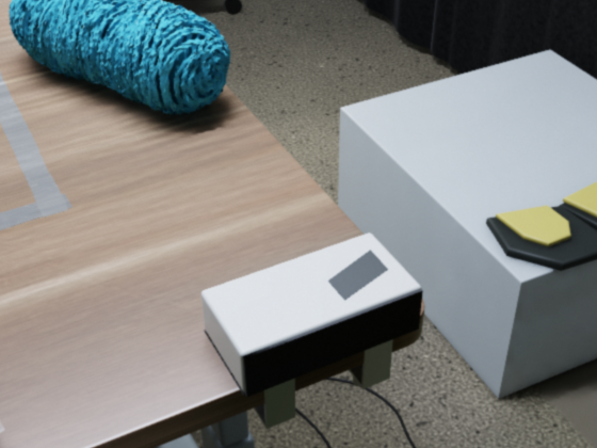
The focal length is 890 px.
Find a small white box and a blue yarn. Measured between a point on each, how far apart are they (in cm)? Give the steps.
Small white box: pixel (340, 312), depth ≈ 61.5 cm
Blue yarn: pixel (128, 46), depth ≈ 85.9 cm
Difference in the image plane ≈ 29.8 cm
Depth difference = 85.9 - 61.5 = 24.4 cm
Straight-line distance = sqrt(difference in the image plane^2 + depth difference^2) = sqrt(29.8^2 + 24.4^2) = 38.5 cm
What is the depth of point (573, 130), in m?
1.852
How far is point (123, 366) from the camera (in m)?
0.639
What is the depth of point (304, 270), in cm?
65.0
